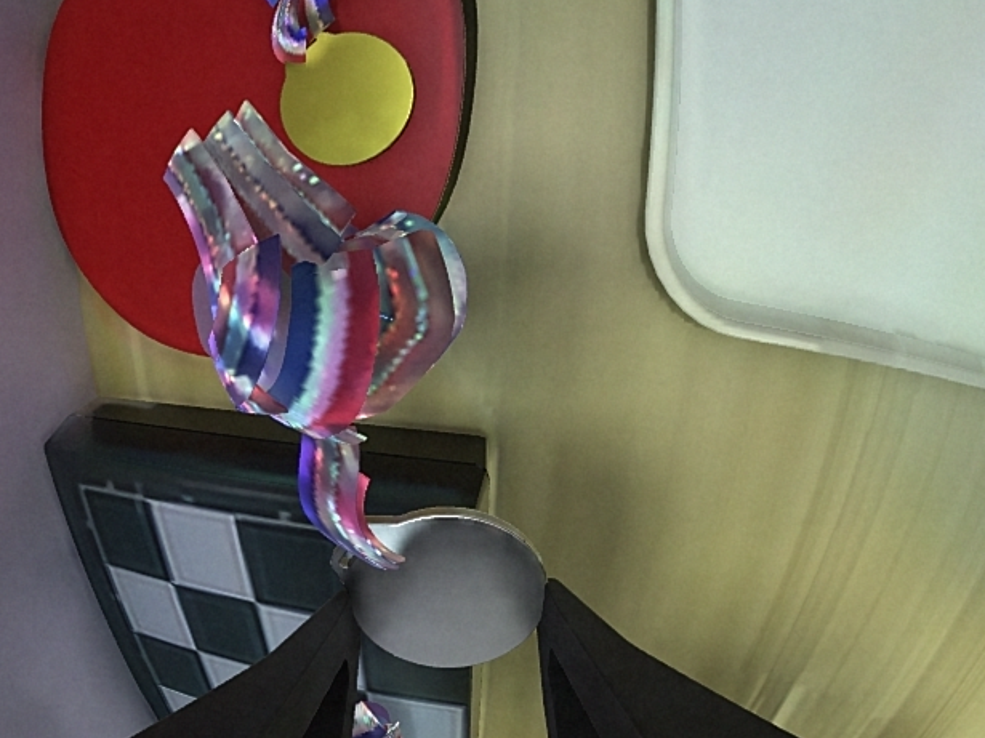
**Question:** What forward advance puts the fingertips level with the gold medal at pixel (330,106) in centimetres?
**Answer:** 7.1

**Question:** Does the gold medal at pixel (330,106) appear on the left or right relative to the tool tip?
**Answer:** left

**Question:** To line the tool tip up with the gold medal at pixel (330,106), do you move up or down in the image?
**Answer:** up

